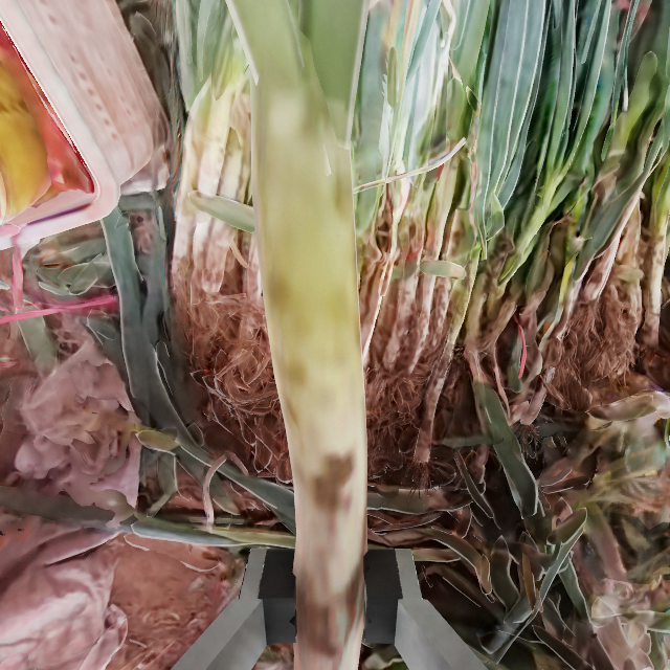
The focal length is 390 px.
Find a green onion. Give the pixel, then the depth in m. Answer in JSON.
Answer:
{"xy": [308, 88], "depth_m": 0.084}

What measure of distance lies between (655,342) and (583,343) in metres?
0.116

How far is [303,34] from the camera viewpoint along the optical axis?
83 mm

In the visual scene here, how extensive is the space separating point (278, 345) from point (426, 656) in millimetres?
83

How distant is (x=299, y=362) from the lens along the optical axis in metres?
0.093

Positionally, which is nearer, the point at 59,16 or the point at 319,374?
the point at 319,374

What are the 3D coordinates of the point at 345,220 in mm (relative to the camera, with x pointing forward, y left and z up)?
(94, -3, 27)

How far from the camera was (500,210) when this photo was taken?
1.700ft

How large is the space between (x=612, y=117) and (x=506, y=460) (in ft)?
1.588

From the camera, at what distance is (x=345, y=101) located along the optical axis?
89 mm

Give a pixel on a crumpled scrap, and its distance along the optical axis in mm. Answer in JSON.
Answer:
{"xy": [59, 504], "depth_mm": 556}

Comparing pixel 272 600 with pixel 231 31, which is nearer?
pixel 272 600

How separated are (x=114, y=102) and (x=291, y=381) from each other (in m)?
0.494

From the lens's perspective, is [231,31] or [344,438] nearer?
[344,438]

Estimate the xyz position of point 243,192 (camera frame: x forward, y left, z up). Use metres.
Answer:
(0.503, 0.118, 0.184)

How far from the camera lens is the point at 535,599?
521 mm

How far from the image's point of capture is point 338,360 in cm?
9.6

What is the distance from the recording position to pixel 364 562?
0.112 metres

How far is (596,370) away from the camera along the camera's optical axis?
0.543 metres
